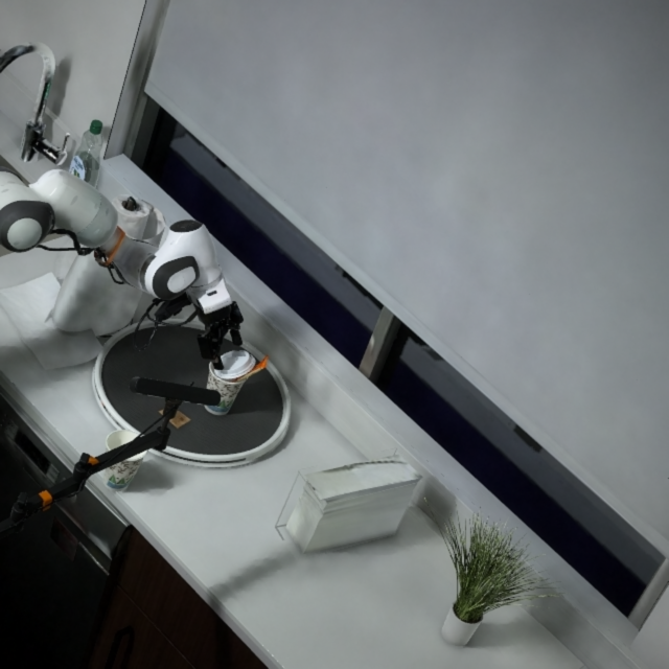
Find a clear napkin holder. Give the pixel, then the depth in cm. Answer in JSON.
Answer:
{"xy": [307, 515], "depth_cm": 370.7}

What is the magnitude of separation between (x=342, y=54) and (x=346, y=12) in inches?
3.79

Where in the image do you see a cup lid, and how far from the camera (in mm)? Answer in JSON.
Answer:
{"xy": [235, 367], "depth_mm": 3906}

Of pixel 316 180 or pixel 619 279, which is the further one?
pixel 316 180

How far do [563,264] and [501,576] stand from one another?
0.638m

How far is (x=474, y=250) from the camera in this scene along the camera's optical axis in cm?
377.1

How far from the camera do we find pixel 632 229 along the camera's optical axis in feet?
11.380

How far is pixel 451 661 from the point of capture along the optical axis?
3685mm

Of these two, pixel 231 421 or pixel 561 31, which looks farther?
pixel 231 421

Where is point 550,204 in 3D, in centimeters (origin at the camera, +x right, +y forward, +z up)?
(43.4, 359.2, 26.1)

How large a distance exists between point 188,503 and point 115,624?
1.197ft

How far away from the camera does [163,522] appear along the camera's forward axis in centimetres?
373.6

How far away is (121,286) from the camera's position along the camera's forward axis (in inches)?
157.83

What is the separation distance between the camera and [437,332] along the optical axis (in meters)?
3.916

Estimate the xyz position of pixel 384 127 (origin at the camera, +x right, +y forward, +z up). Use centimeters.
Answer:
(10.7, 384.6, 44.6)

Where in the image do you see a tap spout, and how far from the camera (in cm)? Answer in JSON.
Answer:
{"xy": [42, 49], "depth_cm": 426.8}

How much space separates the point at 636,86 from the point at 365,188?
775 millimetres

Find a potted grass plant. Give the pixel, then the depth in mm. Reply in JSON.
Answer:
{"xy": [475, 591], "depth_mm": 3600}

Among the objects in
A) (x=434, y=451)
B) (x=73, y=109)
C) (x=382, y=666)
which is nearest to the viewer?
(x=382, y=666)

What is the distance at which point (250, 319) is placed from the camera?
4212mm

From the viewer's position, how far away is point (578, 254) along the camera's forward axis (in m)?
3.580
